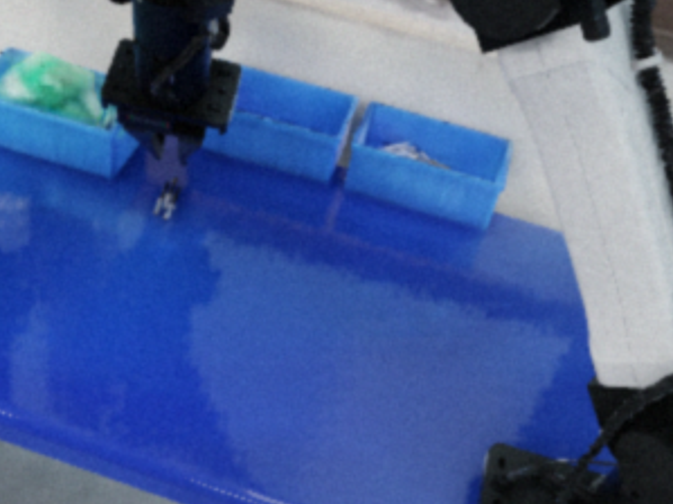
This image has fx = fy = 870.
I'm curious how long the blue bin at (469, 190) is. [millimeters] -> Maybe 140 millimeters.
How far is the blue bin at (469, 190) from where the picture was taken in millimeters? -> It's roughly 773 millimeters from the lens.
